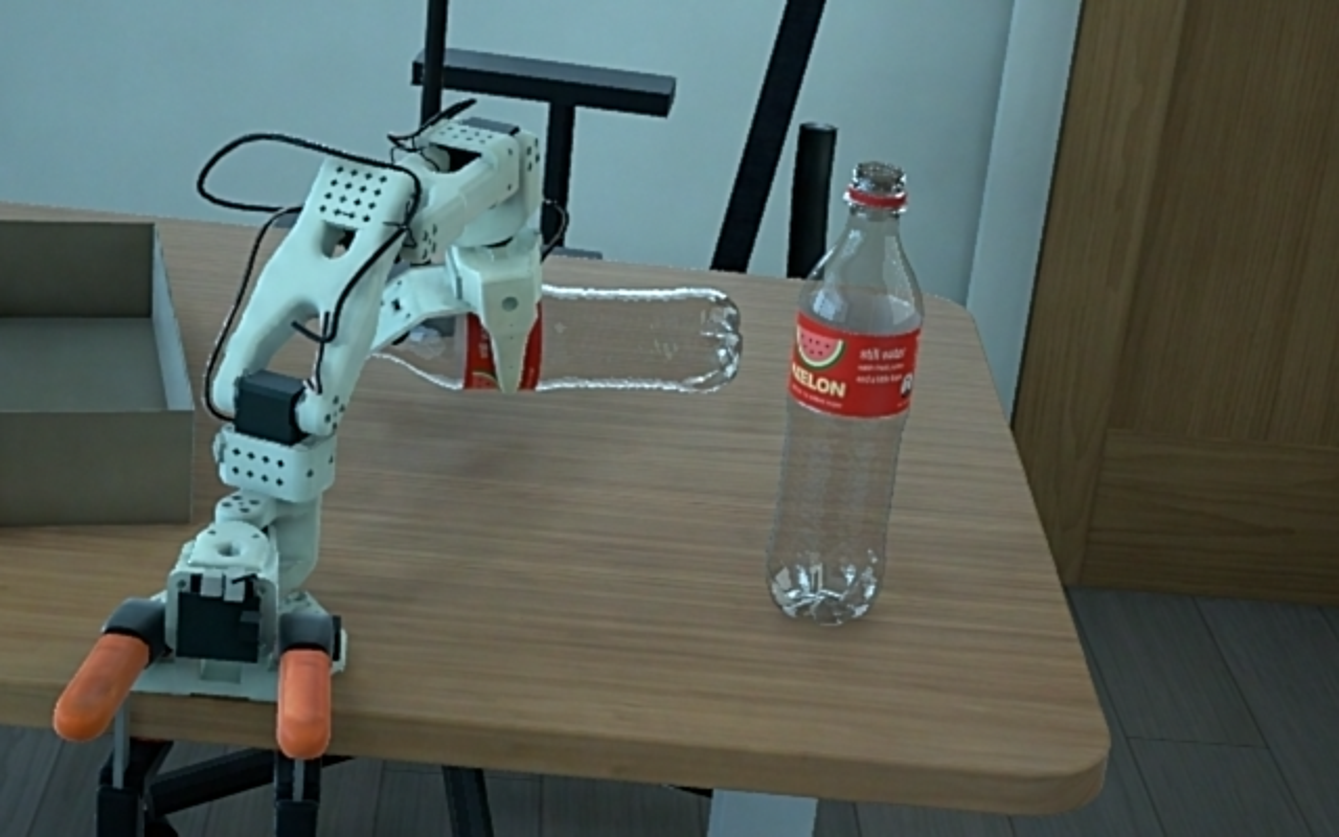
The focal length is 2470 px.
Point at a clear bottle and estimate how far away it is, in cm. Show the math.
Location: (666, 323)
Edge pixels: (629, 389), (630, 291)
Span in the image = √((630 - 629)² + (389 - 291)²) = 98 px
Real span ≈ 5.9 cm
Depth = focal length × real span / span in the image = 2470 × 5.9 / 98 = 148.7 cm
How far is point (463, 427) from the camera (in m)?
1.509
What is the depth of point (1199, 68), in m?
2.866
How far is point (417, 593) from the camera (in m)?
1.300
